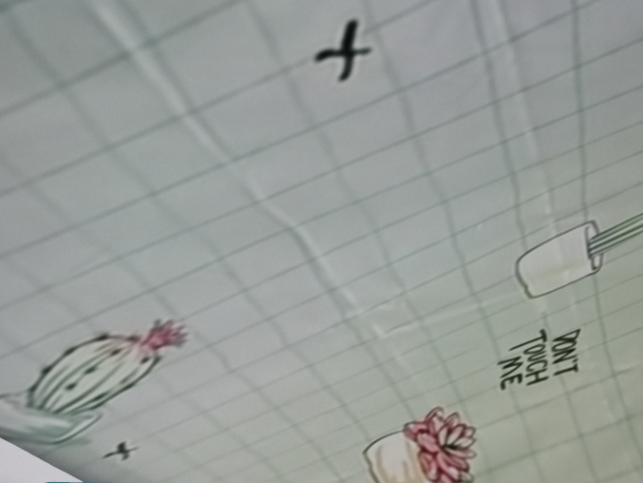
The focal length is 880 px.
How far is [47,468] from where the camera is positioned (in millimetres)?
499

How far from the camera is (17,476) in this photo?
46.7cm

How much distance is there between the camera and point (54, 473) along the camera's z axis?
50.4 centimetres

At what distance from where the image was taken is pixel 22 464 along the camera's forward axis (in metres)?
0.48

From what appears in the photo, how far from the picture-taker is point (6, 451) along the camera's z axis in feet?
1.53

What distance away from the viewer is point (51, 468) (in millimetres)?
504

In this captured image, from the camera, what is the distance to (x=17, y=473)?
46.8 centimetres
